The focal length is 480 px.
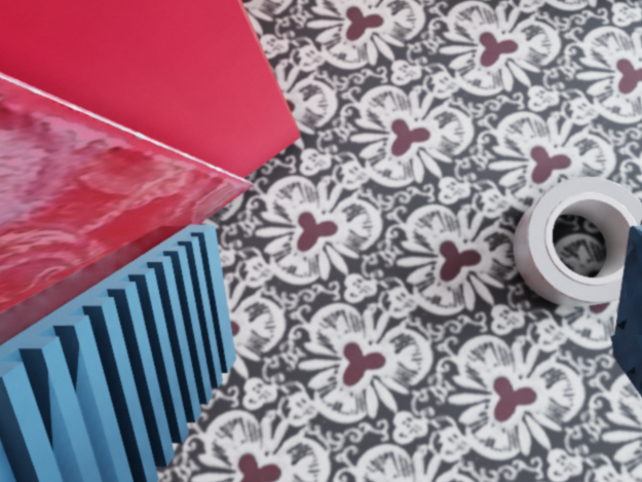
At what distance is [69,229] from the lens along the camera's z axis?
13.4cm

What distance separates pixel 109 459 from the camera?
0.052m

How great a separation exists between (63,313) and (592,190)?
0.140 meters

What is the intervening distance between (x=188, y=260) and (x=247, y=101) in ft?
0.269

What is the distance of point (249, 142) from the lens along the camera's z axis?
15.9cm

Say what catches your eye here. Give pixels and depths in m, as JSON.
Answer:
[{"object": "small tape roll", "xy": [532, 266], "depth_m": 0.138}]

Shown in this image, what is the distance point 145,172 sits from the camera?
5.16 inches

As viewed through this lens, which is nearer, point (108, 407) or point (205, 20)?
point (108, 407)

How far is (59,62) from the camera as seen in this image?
0.334 feet

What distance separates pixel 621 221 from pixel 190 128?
0.130m

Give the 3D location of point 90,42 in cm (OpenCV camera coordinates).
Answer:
(-4.3, -3.8, 10.1)

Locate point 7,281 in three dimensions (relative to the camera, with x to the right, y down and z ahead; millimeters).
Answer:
(-79, 11, 138)

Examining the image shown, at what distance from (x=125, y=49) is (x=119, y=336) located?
0.245 feet

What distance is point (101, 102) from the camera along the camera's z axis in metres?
0.115

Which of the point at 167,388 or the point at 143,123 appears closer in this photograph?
the point at 167,388

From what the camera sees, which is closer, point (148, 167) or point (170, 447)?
point (170, 447)

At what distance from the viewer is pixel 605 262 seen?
149 mm

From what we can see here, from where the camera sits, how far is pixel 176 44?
0.112 m
